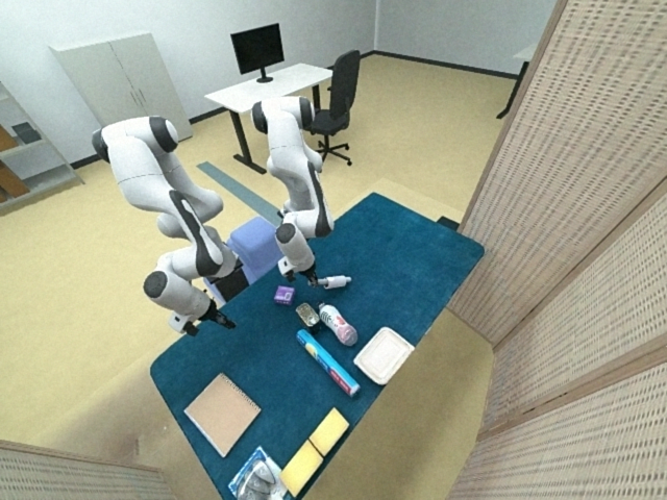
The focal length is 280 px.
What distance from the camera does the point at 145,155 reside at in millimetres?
736

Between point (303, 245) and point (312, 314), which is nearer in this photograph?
point (303, 245)

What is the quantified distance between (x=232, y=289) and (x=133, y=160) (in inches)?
31.04

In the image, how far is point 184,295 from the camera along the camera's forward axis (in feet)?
2.471

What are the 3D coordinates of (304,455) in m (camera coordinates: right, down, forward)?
(-0.084, 0.604, 0.817)

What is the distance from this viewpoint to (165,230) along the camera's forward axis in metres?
1.013

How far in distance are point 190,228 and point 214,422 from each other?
63.3 centimetres

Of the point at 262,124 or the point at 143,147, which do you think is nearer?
the point at 143,147

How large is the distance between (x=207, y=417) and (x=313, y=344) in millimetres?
408

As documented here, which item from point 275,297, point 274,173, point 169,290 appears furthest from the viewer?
point 274,173

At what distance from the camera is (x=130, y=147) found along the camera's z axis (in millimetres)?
715

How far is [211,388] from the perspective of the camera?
97.2cm

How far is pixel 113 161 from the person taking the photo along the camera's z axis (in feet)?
2.339

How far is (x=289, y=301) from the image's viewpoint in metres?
1.168

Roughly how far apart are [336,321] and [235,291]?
611 millimetres

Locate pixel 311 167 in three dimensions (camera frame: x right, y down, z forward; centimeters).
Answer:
(-7.3, -26.9, 90.3)

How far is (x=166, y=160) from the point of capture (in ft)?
2.991
